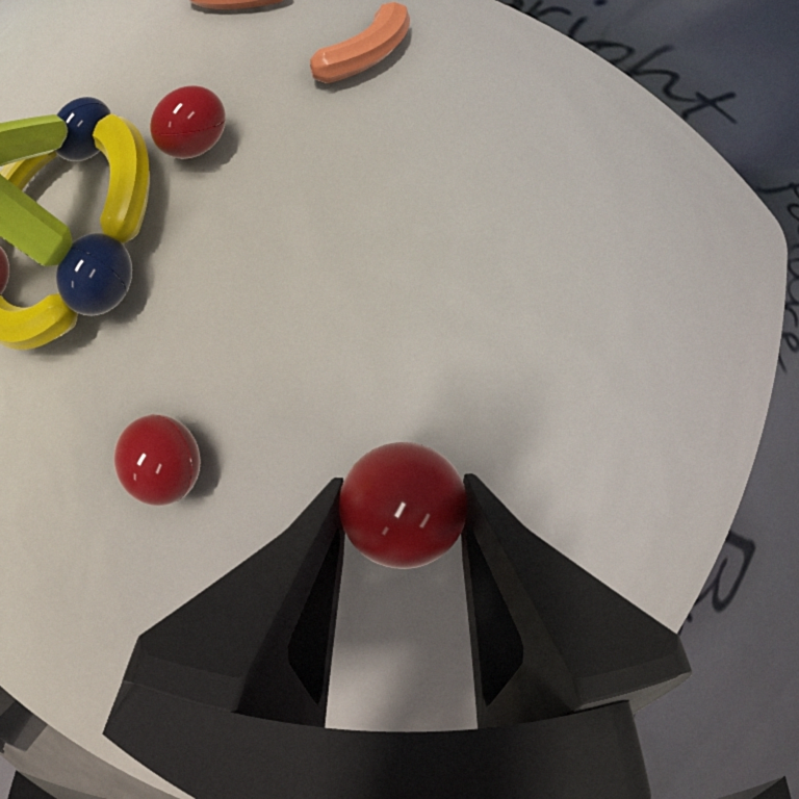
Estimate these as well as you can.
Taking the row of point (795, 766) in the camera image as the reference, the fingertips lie above it.
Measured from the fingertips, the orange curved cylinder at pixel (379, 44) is 20.2 cm away.
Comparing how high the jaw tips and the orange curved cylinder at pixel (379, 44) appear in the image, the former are lower.
